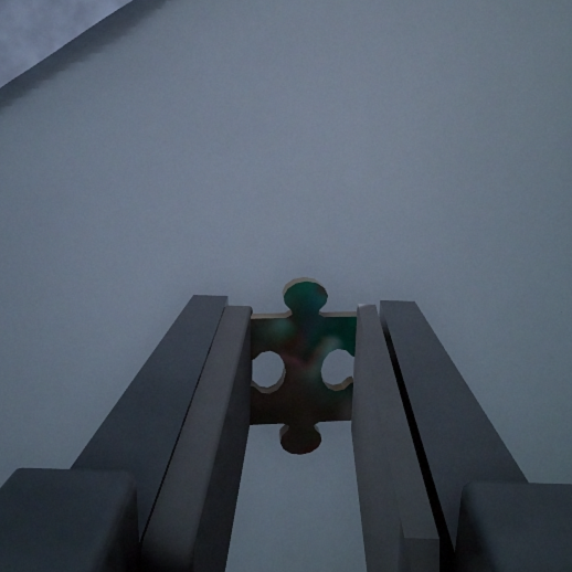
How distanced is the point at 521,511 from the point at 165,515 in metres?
0.02

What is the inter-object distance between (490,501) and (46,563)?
0.02m

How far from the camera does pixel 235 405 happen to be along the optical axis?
6.2 centimetres

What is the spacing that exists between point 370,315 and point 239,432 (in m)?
0.02

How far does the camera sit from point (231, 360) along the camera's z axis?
63 mm

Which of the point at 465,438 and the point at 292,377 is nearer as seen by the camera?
the point at 465,438

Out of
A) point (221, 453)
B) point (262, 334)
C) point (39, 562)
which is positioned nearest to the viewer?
point (39, 562)

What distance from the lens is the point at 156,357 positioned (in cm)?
6.3

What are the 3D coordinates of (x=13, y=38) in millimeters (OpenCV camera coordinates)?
(-46, -42, 116)

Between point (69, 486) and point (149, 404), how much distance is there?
1.8cm

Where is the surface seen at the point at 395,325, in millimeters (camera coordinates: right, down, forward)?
(12, 4, 72)

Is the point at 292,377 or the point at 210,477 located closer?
the point at 210,477

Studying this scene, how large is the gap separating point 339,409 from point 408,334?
0.053 feet

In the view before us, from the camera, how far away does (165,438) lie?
0.162 feet

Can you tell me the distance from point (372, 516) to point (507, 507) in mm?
23

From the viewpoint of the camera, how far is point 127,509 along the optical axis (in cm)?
3.6

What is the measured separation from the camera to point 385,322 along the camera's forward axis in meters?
0.07

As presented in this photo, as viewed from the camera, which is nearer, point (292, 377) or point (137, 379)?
point (137, 379)

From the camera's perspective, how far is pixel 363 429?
0.07 metres

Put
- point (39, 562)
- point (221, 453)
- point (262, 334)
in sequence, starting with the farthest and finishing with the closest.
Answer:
point (262, 334), point (221, 453), point (39, 562)

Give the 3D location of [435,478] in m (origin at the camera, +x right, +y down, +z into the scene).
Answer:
(0.010, 0.013, 0.045)

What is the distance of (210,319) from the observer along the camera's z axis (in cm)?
7.2

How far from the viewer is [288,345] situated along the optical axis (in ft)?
0.25
